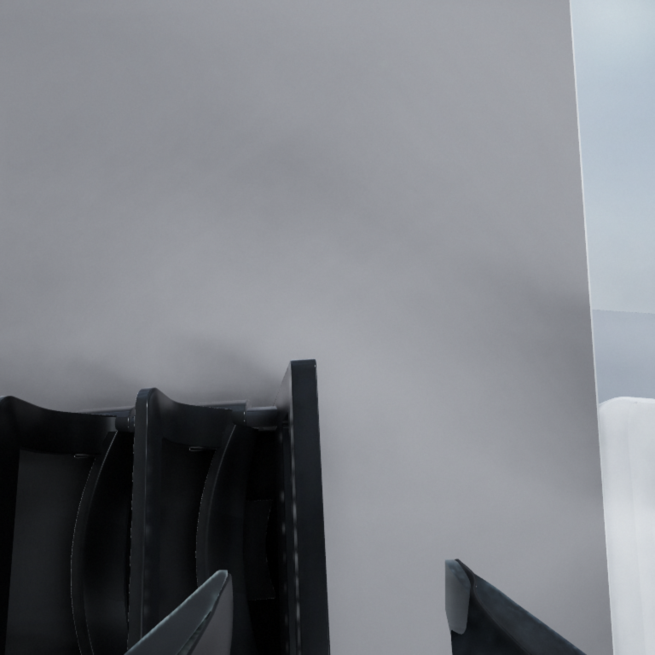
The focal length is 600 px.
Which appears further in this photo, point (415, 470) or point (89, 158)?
point (89, 158)

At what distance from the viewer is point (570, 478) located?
0.26m

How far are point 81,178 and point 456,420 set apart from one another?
211mm

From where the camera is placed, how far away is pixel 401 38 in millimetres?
324

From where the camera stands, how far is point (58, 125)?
30.3 cm

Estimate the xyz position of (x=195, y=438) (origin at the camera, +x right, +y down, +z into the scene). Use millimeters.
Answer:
(-48, 41, 221)

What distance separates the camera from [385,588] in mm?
241

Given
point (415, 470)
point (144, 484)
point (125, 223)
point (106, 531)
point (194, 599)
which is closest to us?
point (194, 599)

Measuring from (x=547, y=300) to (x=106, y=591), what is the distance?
8.69 inches

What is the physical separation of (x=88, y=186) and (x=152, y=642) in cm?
25.0

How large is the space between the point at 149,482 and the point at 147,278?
0.407 ft

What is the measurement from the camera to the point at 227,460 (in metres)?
0.23

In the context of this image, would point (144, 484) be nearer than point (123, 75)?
Yes

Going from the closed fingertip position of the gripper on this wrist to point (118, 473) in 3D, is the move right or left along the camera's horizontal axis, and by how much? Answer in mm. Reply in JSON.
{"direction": "left", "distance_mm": 83}

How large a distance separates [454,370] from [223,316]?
107mm

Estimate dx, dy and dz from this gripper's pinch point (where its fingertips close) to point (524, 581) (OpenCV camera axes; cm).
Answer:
(7.6, 4.9, 12.4)

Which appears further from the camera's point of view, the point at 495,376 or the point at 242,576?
the point at 495,376

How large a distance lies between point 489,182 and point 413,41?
0.09 metres

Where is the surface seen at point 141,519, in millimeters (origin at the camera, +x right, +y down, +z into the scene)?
(-54, 55, 174)

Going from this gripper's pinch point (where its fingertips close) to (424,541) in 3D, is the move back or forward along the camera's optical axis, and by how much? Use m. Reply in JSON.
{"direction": "forward", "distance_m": 0.128}

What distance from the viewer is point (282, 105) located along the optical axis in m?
0.31

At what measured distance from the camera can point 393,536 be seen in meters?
0.25

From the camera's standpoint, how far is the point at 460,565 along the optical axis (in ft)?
0.38

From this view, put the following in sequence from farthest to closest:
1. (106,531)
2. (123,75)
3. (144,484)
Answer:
(123,75) → (106,531) → (144,484)

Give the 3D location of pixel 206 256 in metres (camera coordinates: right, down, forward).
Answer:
(-0.057, -0.033, 0.283)

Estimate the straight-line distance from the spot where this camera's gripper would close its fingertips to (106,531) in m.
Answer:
0.14

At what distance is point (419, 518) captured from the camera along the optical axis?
24.9 cm
